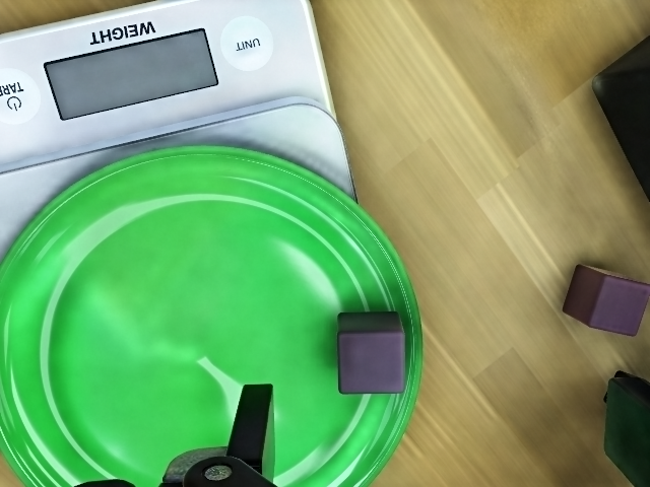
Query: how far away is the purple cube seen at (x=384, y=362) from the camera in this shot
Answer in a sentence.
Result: It's about 224 millimeters away.
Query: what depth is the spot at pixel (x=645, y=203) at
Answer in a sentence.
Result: Its depth is about 293 millimeters.
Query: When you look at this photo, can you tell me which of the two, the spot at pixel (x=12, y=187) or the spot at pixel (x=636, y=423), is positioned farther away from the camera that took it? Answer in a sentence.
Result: The spot at pixel (x=12, y=187) lies farther out.
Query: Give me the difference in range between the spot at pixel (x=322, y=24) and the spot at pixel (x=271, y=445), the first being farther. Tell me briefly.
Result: Approximately 116 millimeters.
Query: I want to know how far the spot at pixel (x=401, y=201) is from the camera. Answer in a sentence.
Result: I'd say 276 millimeters.
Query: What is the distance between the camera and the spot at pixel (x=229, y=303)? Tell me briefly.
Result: Around 239 millimeters.
